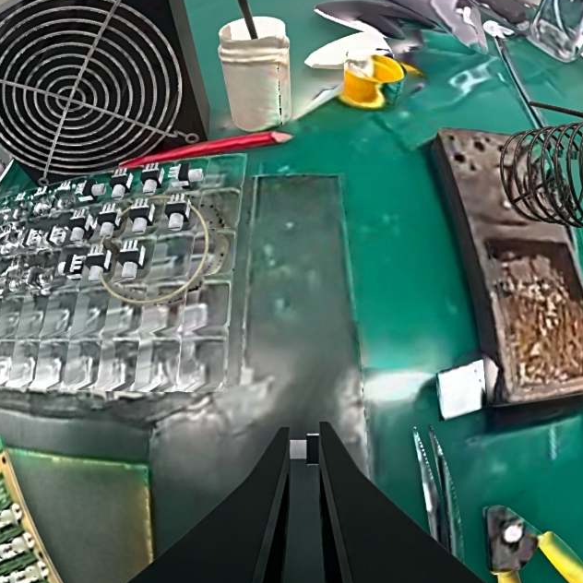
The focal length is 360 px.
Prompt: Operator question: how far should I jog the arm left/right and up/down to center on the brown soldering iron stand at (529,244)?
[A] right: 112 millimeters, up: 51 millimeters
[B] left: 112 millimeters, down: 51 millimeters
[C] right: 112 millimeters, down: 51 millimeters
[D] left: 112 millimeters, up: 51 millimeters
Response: A

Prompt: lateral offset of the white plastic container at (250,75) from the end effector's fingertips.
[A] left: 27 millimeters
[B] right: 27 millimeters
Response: A

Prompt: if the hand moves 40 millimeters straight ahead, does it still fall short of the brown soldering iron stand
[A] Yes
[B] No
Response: A

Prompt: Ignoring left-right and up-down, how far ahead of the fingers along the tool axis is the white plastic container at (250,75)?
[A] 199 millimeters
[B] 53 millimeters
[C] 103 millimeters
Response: C

